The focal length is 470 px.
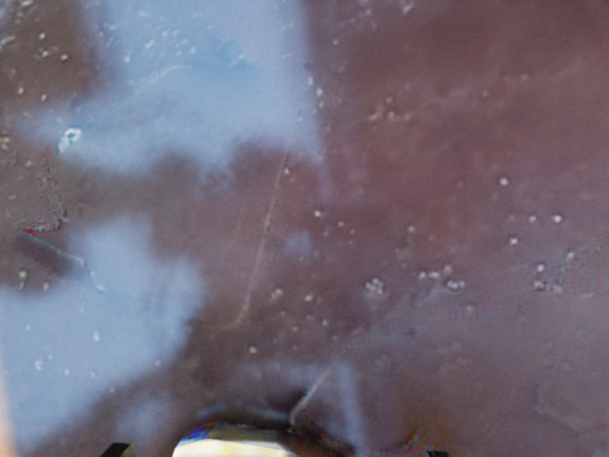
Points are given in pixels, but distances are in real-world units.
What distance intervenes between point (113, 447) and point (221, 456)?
2.00 inches

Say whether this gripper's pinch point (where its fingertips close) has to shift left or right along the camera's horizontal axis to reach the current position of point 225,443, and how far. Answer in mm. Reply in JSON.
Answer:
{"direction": "left", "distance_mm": 22}

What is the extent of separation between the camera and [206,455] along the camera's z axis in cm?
17.5

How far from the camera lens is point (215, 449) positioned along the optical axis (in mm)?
176

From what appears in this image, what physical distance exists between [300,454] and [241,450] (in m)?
0.022

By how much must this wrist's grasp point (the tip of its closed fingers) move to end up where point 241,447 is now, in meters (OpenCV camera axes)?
(-0.016, 0.007, 0.022)

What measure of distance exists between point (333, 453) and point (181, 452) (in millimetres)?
59

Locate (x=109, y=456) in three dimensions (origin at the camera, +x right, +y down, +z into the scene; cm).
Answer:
(-5.4, 6.3, 13.1)

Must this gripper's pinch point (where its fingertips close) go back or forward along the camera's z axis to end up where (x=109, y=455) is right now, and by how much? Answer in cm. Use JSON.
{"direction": "back", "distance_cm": 2.2}

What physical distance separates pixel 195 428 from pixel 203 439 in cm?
1.5

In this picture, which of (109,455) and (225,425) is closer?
(109,455)

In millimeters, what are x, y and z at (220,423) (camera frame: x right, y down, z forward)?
(-34, 79, 191)

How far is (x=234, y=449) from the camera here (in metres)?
0.175

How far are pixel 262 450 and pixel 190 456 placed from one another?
0.027 meters

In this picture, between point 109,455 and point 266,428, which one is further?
point 266,428

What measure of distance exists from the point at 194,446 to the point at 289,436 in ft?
0.121

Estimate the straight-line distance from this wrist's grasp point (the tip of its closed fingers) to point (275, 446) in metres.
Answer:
0.026

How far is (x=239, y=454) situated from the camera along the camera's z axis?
17.5 centimetres

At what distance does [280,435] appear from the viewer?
0.617 feet

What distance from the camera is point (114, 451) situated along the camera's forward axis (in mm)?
133

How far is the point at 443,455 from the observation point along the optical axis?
0.436 ft

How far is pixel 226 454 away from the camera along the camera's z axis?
175 millimetres

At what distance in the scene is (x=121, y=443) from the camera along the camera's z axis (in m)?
0.138

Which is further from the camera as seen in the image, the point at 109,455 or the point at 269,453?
the point at 269,453

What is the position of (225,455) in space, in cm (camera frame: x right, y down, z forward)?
(-2.9, 8.4, 17.5)
